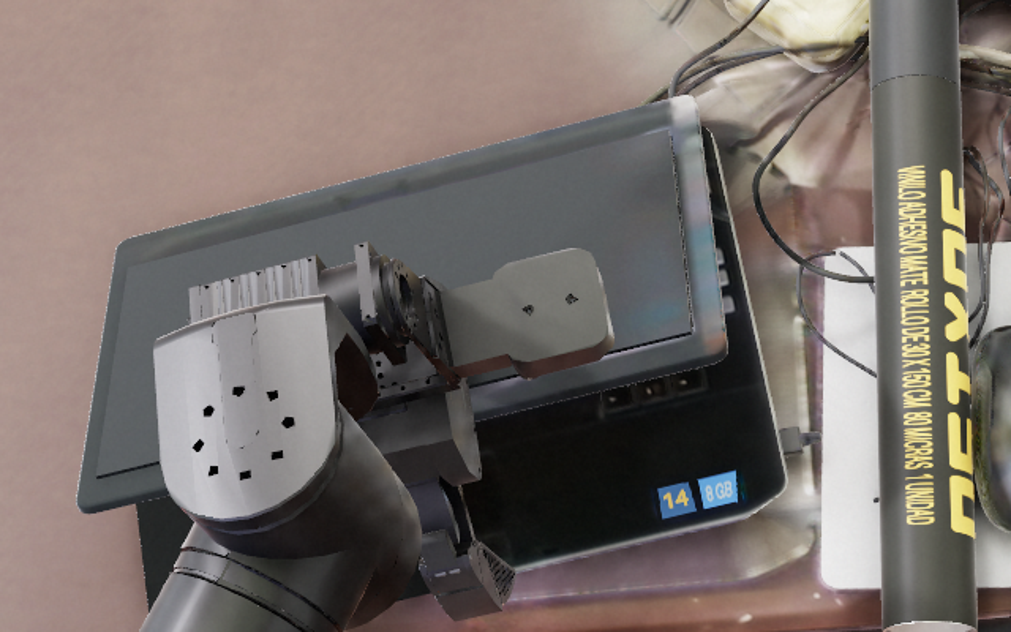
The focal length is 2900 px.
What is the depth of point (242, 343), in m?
1.182
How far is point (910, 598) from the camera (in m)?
1.482
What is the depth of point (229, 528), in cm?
115.3
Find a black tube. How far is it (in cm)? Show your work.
Location: (934, 342)
Edges: (876, 355), (968, 353)
Apparent size = √((968 - 876)² + (355 - 353)²) = 92 px
Physical size ≈ 4.8 cm
Depth = focal length × physical size / apparent size = 2900 × 4.8 / 92 = 151.3 cm
